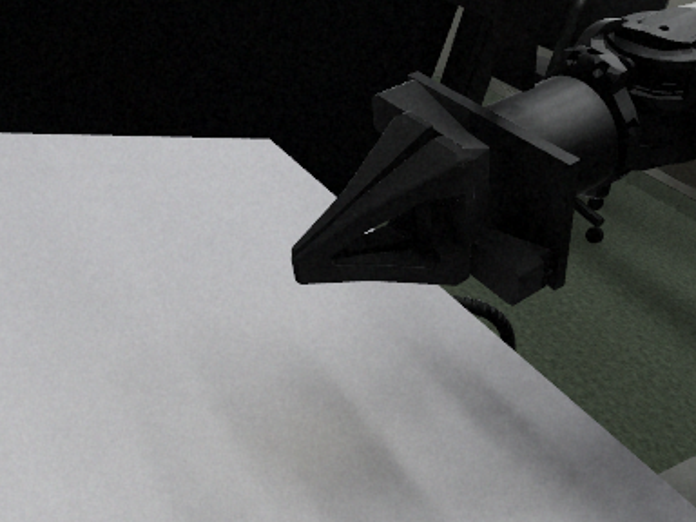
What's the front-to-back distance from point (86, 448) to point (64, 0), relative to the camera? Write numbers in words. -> nine hundred forty millimetres
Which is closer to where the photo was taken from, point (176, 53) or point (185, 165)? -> point (185, 165)
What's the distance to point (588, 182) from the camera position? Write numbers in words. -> three hundred ten millimetres
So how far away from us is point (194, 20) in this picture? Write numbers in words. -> one thousand three hundred fifty-six millimetres
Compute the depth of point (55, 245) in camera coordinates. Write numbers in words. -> four hundred thirty-two millimetres
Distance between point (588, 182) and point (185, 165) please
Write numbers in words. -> three hundred seventy-one millimetres
